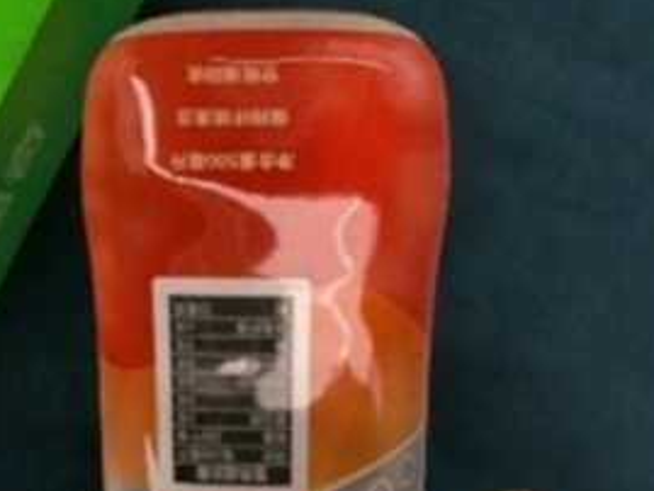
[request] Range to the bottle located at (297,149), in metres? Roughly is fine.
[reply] 0.11
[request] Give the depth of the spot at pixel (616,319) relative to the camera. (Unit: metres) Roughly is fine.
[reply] 0.18
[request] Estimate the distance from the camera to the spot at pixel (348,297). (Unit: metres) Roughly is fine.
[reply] 0.11
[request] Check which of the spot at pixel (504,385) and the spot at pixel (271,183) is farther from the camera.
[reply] spot at pixel (504,385)
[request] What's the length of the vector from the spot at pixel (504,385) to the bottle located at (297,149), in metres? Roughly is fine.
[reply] 0.09
